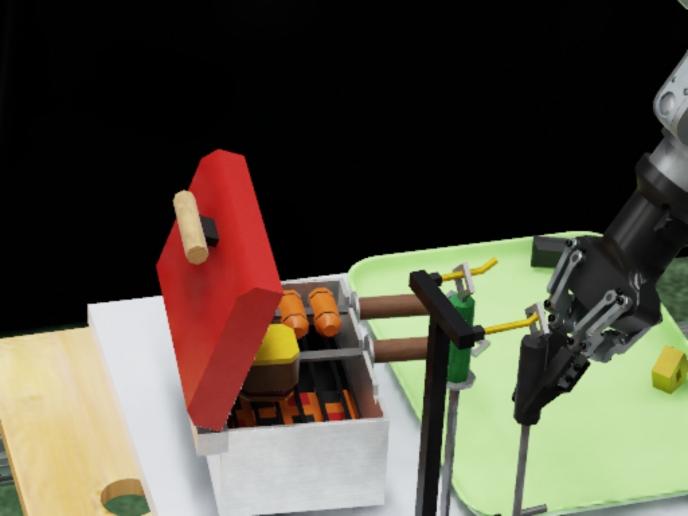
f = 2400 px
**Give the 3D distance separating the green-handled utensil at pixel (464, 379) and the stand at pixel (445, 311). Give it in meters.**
0.11 m

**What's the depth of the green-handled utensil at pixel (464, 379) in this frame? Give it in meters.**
1.75 m

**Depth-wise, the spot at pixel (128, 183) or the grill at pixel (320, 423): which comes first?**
the grill at pixel (320, 423)

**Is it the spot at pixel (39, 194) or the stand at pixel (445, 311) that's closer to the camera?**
the stand at pixel (445, 311)

